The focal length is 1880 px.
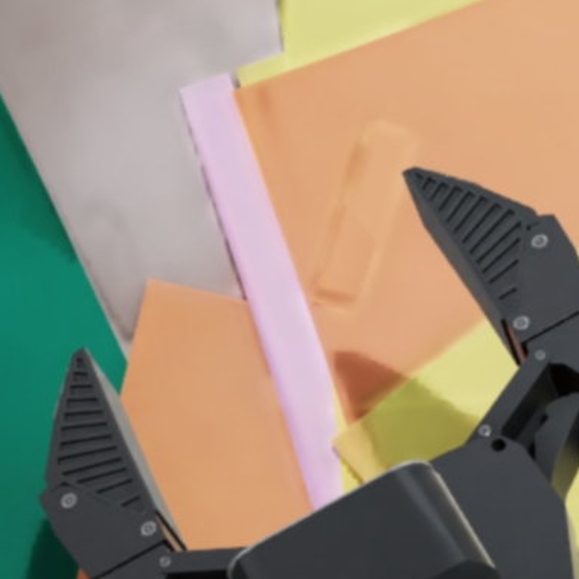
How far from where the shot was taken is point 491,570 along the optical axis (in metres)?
0.363

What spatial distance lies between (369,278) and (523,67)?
99 millimetres

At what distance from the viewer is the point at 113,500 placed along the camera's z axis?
52.7 cm

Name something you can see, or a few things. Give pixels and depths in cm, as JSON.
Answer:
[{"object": "long pink paper strip", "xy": [294, 331], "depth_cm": 69.4}]

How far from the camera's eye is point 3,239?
726mm

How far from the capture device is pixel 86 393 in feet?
1.807

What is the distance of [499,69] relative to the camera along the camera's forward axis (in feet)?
2.315

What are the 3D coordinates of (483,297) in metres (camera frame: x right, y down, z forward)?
(0.055, 0.002, 0.532)

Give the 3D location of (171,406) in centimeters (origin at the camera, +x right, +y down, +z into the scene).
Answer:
(-4.4, 4.3, 69.7)

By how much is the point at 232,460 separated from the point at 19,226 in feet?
0.417

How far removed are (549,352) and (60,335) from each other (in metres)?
0.257

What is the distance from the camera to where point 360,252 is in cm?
69.6

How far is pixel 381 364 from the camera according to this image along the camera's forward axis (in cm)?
68.4

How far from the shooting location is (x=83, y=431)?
1.782 ft

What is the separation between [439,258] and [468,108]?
0.059 meters
